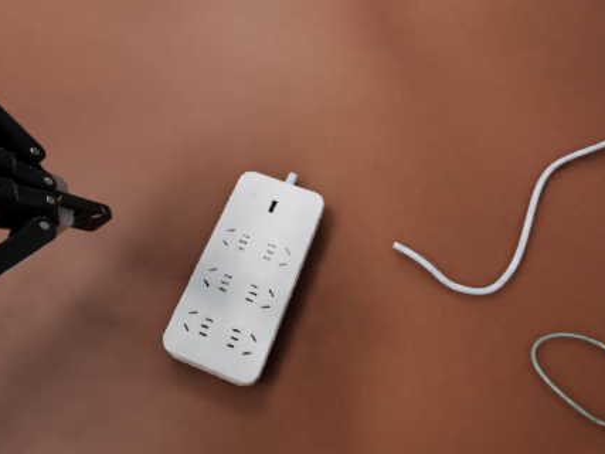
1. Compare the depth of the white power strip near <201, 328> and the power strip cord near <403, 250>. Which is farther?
the power strip cord
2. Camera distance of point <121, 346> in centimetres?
34.9 cm
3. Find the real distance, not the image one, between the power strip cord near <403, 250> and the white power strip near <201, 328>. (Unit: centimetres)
19.8 cm
